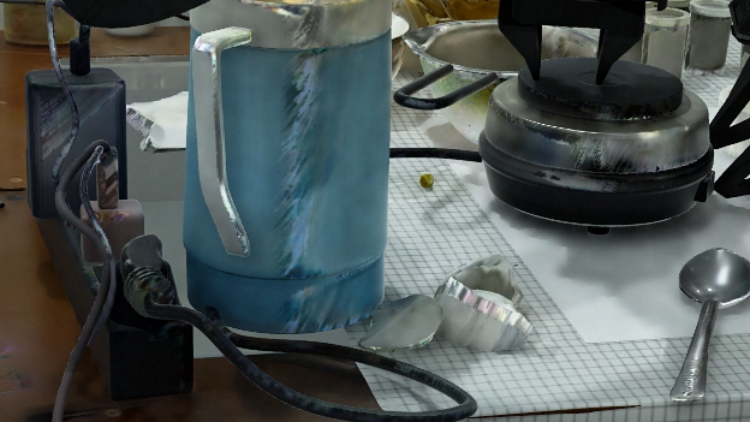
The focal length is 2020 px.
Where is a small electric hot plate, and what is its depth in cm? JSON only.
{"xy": [640, 170], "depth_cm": 113.5}
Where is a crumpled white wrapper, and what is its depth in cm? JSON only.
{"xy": [492, 292], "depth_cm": 101.2}
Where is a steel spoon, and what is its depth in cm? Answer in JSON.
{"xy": [726, 278], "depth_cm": 109.1}
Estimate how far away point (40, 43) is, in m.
1.477
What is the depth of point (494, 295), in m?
1.010
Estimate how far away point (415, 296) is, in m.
1.036
